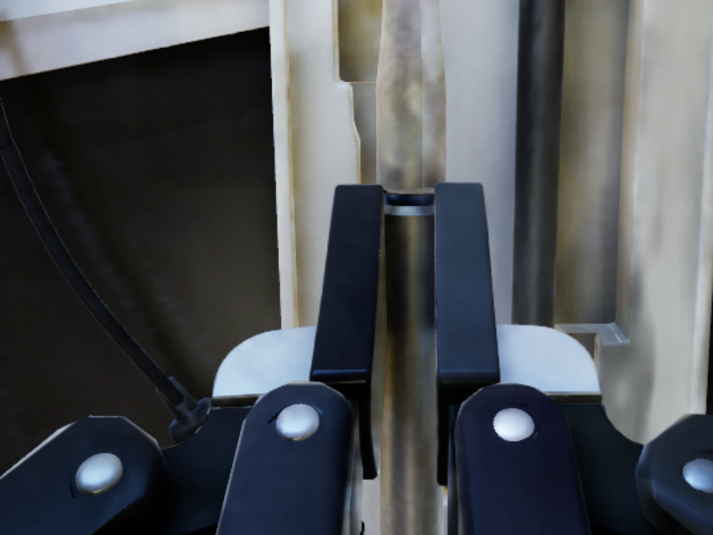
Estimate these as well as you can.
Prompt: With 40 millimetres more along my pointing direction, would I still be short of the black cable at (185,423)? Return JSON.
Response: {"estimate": false}

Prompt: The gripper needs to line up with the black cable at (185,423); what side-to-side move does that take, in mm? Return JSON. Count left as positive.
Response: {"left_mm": 53}

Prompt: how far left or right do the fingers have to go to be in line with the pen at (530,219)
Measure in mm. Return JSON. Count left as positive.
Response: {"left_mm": -23}

